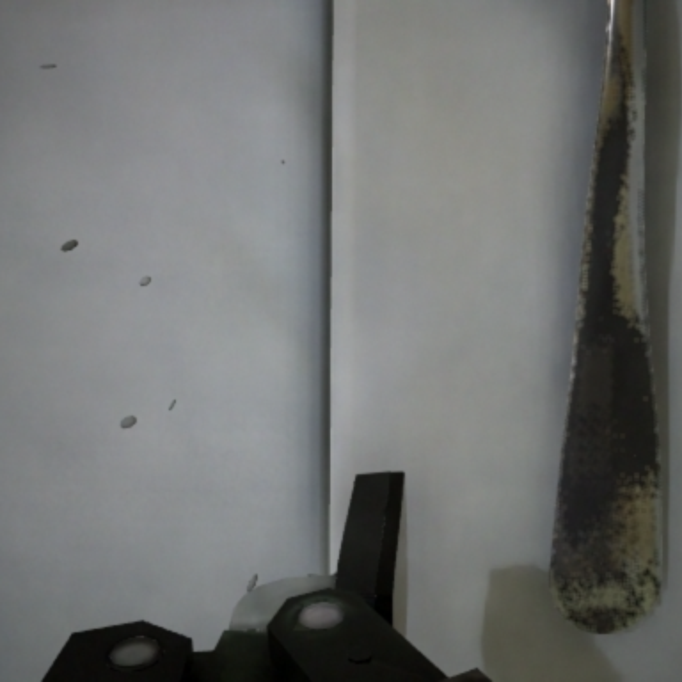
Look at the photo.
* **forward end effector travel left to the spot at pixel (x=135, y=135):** 4.6 cm
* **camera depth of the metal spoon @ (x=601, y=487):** 18.4 cm
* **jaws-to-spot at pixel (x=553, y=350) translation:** left: 1.0 cm, then up: 1.8 cm, then forward: 2.4 cm
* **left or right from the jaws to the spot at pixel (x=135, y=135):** left
